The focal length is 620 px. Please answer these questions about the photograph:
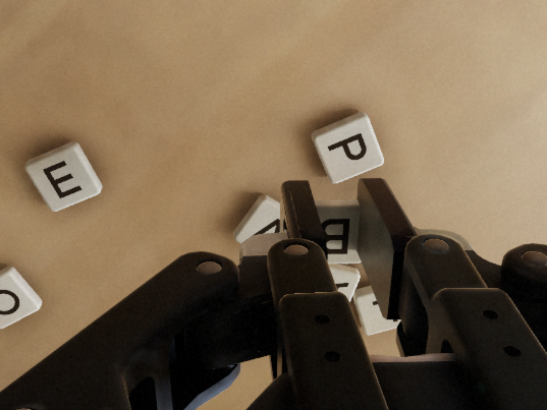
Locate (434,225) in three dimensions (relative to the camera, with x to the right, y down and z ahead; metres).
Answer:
(0.056, 0.007, 0.219)

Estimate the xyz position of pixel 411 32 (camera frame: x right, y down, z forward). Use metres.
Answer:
(0.042, -0.053, 0.188)

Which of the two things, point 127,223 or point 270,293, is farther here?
point 127,223

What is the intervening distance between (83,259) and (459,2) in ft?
0.489

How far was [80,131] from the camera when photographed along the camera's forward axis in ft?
0.637

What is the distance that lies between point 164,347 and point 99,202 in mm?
109

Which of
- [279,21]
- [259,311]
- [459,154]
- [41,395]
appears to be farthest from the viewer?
[459,154]

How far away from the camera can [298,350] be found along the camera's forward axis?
94mm

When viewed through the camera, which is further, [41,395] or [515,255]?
[515,255]

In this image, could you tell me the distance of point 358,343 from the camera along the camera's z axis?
9.6 cm

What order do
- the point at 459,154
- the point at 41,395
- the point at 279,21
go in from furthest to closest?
the point at 459,154, the point at 279,21, the point at 41,395

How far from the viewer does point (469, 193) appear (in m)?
0.214

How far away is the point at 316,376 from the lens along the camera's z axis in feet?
0.291

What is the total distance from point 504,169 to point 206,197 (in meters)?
0.101

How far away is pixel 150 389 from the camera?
109 mm

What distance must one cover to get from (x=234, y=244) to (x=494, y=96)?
0.098 meters

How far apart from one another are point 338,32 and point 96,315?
0.433ft

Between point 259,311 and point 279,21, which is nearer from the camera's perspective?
point 259,311

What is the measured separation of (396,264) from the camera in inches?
5.45

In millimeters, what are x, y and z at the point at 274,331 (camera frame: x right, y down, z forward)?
(0, 26, 128)

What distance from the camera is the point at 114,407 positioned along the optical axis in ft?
0.289

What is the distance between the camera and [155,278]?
11.8 cm

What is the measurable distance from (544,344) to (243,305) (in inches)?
2.43
